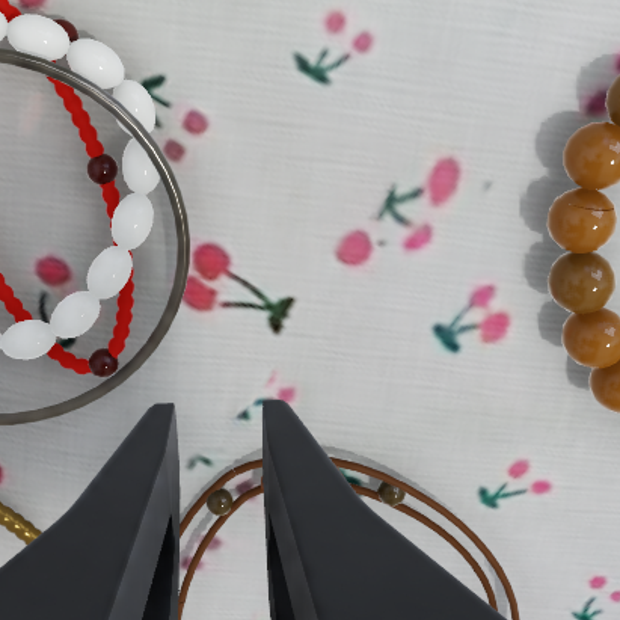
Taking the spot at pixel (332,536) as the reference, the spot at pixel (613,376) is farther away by 78 mm.
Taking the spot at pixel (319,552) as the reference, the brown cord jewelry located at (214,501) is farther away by 88 mm.
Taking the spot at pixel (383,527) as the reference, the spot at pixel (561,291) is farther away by 69 mm.
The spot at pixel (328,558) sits 72 mm from the camera.
